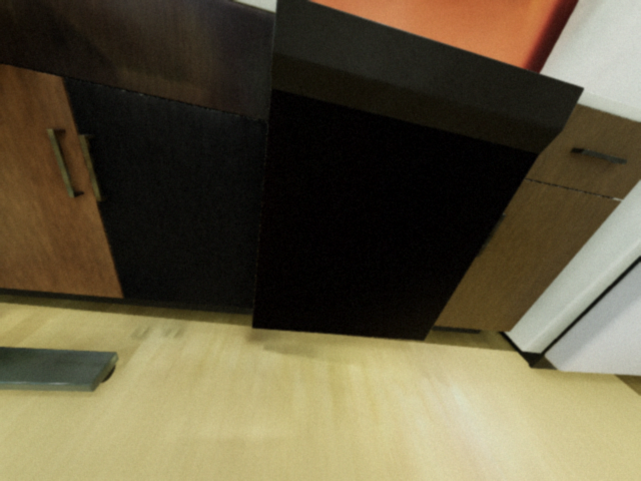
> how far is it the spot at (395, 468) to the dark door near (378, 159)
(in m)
0.726 metres
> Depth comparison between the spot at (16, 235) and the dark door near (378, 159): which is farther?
The spot at (16, 235)
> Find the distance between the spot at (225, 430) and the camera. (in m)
0.525 metres
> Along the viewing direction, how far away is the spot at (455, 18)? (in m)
0.887 metres
